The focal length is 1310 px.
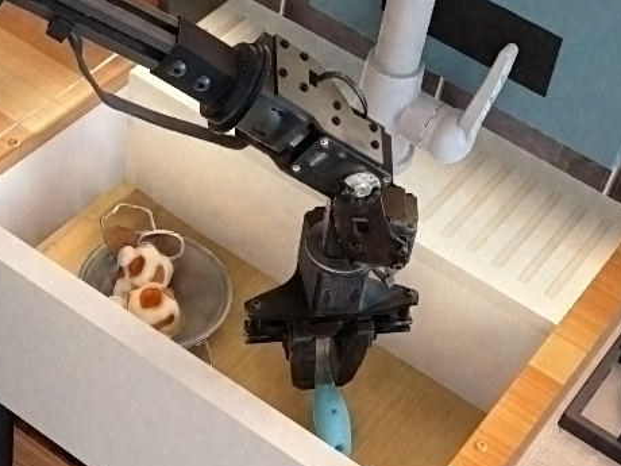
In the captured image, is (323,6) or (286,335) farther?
(323,6)

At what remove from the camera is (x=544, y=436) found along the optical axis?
0.675 meters

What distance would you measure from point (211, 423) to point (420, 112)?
0.727 ft

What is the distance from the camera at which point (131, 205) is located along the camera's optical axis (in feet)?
2.835

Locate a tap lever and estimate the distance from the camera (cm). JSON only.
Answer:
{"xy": [451, 130], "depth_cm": 76.5}

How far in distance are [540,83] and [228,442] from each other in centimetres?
27.3

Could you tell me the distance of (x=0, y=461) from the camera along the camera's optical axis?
984 millimetres

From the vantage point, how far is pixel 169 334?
32.26 inches

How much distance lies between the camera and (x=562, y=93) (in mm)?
756

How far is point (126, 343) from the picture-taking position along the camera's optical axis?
0.708 meters

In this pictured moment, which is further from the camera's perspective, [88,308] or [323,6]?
[323,6]

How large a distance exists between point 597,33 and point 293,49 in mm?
176

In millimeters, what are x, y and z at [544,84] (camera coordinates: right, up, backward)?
(136, 86, -760)

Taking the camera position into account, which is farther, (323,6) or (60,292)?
(323,6)

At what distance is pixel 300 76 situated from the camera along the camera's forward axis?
2.094ft

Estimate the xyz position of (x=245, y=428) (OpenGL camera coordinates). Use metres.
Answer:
(-0.034, -0.102, -0.684)

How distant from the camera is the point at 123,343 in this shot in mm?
708

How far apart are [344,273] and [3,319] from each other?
216 mm
